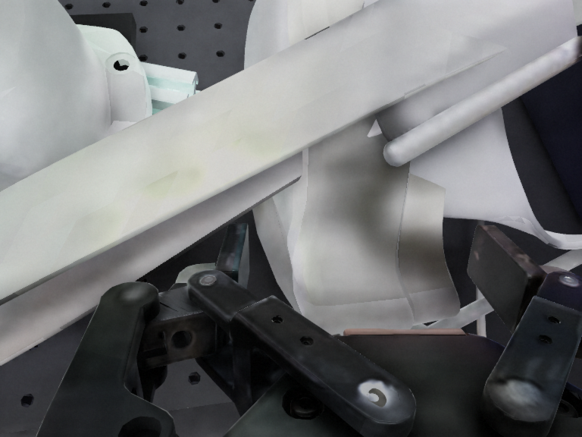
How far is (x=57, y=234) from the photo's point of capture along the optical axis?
0.386 ft

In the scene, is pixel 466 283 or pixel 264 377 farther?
pixel 466 283

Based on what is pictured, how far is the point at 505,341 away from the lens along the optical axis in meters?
0.230

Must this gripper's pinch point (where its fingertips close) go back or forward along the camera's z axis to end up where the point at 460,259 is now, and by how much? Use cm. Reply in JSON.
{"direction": "forward", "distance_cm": 7.3}

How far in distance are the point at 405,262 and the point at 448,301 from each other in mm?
23

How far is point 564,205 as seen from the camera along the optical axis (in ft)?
0.870

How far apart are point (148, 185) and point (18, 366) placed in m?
0.143

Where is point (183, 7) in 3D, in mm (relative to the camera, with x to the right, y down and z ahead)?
(-76, -149, 300)

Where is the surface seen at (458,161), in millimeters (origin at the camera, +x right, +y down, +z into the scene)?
(62, -21, 156)

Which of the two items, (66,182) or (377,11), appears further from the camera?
(377,11)

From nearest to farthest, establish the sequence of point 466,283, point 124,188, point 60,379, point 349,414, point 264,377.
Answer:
point 349,414 < point 264,377 < point 124,188 < point 60,379 < point 466,283

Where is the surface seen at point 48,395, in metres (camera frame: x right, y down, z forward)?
(-0.113, 0.082, 0.197)

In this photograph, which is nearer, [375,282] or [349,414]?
[349,414]

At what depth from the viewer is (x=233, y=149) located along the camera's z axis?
0.128m

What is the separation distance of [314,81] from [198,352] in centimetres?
9.2

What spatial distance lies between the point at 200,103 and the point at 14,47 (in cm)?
8.4

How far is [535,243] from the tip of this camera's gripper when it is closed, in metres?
0.145

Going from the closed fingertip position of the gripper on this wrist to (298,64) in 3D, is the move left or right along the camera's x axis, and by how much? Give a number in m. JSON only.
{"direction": "left", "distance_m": 0.024}

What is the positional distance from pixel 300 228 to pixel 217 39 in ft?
0.674

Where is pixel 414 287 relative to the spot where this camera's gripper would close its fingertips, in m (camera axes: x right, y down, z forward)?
(0.014, 0.016, -0.036)

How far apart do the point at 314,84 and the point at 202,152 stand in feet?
0.145

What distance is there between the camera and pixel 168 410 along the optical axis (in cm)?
19.7

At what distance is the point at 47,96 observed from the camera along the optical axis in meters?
0.168

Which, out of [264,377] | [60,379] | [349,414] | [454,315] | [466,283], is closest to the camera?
[349,414]

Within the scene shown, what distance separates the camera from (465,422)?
0.252ft

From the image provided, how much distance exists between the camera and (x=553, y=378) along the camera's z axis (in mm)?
78

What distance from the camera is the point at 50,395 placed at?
19.7 centimetres
